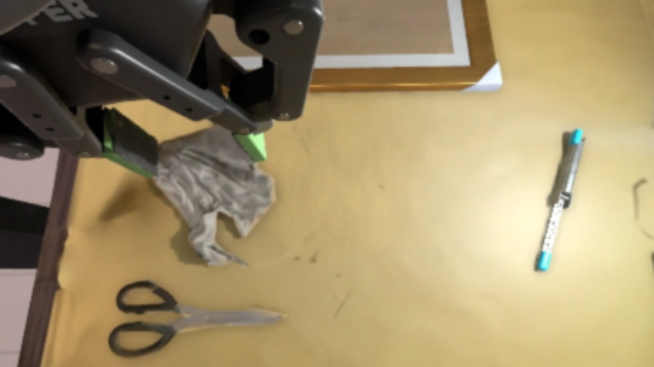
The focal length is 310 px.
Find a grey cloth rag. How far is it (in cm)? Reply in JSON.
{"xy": [213, 174], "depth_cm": 36.5}
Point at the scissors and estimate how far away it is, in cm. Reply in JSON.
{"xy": [270, 317], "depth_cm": 32.8}
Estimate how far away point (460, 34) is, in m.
0.416
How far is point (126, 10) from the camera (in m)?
0.072
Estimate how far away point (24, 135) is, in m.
0.120
